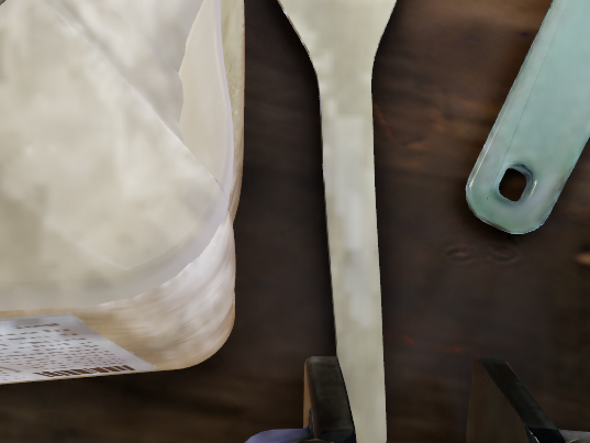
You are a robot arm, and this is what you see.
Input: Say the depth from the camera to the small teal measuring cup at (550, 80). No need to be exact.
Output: About 8 inches.
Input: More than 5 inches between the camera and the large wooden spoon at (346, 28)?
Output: Yes
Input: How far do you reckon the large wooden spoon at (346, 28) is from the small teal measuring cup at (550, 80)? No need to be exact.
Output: Straight line: 2 inches.
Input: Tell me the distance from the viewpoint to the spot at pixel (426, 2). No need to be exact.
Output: 8 inches from the camera.
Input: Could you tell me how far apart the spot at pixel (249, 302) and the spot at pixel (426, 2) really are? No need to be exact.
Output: Straight line: 4 inches.
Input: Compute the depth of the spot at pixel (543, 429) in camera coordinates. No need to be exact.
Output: It's about 5 inches away.
